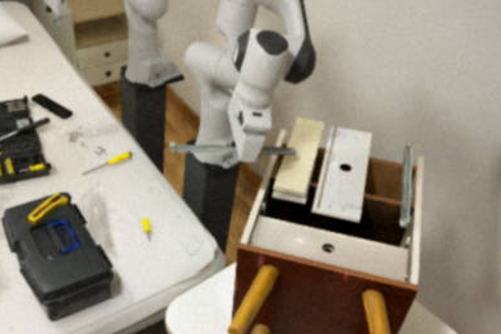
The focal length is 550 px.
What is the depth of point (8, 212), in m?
1.58
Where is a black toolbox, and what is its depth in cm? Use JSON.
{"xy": [84, 283], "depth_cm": 145.3}
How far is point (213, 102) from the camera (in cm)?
171.1
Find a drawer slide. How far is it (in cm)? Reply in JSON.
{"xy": [180, 149], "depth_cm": 127.9}
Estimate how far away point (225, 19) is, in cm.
156.9
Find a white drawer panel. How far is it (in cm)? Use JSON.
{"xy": [338, 196], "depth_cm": 129.7}
